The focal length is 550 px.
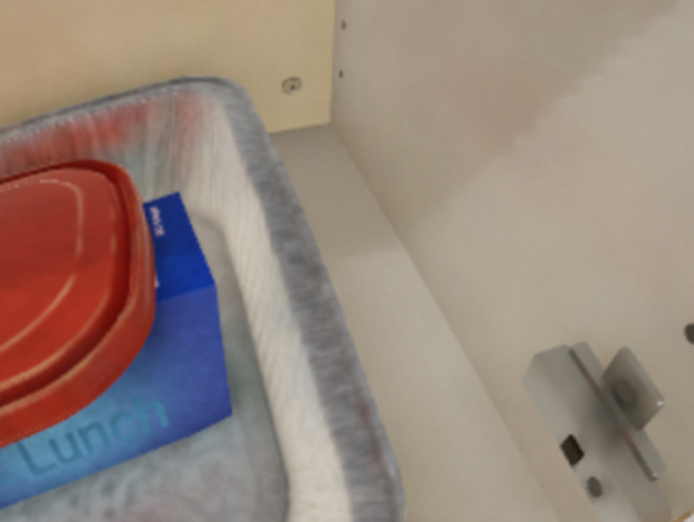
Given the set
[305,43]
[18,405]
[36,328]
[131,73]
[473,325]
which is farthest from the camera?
[305,43]

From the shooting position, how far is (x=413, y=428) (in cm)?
21.0

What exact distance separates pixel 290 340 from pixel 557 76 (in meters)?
0.112

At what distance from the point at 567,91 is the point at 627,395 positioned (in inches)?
3.29

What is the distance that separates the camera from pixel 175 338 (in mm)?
181

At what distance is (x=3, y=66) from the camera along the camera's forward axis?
0.254 metres

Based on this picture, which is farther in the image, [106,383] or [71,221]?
[71,221]

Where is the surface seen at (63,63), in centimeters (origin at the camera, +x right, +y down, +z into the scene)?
(-15.7, -11.3, 26.9)

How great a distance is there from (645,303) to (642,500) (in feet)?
0.170

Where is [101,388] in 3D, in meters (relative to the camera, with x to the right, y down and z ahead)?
(-0.068, 0.032, 0.139)

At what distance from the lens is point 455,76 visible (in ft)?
0.635

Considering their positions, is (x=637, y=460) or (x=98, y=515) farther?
(x=98, y=515)

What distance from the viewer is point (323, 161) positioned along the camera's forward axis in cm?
33.2

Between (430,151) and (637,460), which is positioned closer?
(637,460)

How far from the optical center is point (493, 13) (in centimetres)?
16.1

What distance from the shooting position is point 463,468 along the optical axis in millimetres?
198

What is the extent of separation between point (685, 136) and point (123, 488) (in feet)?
0.692

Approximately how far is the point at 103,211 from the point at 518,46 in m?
0.156

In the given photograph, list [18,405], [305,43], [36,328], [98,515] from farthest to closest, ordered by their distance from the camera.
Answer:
[305,43]
[98,515]
[36,328]
[18,405]

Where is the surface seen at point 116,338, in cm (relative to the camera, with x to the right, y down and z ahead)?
(-6.5, 2.0, 14.5)

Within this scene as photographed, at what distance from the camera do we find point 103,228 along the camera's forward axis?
189mm

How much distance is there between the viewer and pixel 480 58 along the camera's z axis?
0.175 metres

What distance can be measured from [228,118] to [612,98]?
0.168m
